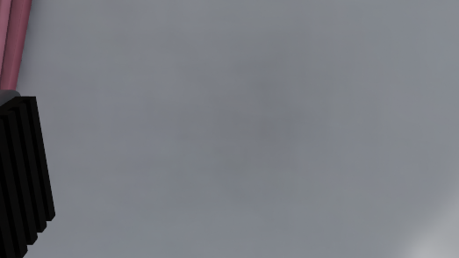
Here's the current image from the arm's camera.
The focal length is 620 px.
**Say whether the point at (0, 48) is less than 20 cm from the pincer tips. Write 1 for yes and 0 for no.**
1

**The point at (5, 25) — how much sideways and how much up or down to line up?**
left: 9 cm / up: 1 cm

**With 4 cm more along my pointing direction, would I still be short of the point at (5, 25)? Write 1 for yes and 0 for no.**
1

